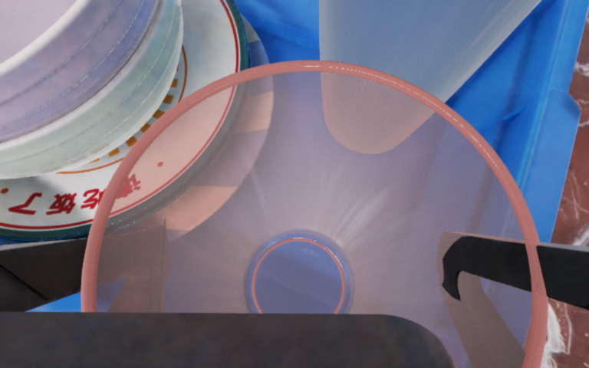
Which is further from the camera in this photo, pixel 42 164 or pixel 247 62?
pixel 247 62

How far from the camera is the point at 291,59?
0.839ft

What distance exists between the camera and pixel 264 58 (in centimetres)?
22.9

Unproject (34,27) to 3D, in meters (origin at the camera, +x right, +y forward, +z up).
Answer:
(-0.133, 0.183, 0.080)

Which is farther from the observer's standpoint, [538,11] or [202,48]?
[202,48]

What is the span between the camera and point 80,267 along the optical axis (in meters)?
0.063

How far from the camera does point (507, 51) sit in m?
0.188

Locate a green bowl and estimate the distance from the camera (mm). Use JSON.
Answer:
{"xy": [52, 145], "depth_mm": 141}

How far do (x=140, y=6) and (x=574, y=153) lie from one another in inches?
10.48

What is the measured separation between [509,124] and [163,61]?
0.157 meters

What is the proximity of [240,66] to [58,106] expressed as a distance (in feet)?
0.333

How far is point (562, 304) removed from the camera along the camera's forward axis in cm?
20.7

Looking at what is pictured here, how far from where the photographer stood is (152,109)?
175 millimetres

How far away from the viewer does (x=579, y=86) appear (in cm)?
25.2

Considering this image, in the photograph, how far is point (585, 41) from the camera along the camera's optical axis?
0.263m

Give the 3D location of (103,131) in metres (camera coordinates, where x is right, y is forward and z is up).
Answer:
(-0.081, 0.152, 0.022)

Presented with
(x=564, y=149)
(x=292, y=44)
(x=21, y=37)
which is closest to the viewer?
(x=564, y=149)
